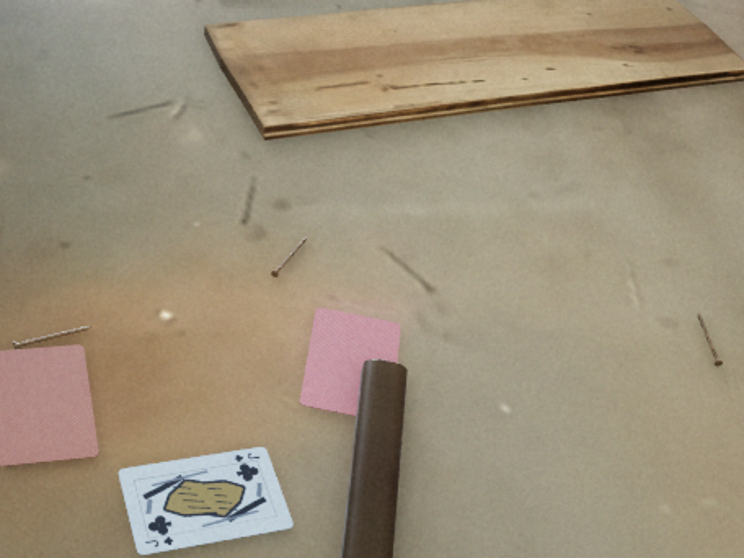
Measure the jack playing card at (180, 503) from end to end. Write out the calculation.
Real size: about 8.6 cm
Endpoints: (127, 513), (278, 485)
Size in pixels = sqrt((278 - 127)^2 + (513 - 485)^2) = 154 px
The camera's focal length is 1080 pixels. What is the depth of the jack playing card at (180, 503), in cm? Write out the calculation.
Distance = focal length * real size / size in pixels = 1080 * 8.6 / 154 = 60.3 cm
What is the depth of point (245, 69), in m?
0.889
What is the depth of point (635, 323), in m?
0.740
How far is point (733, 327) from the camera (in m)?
0.749
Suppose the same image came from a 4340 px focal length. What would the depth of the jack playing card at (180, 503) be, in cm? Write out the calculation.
Distance = focal length * real size / size in pixels = 4340 * 8.6 / 154 = 242.4 cm
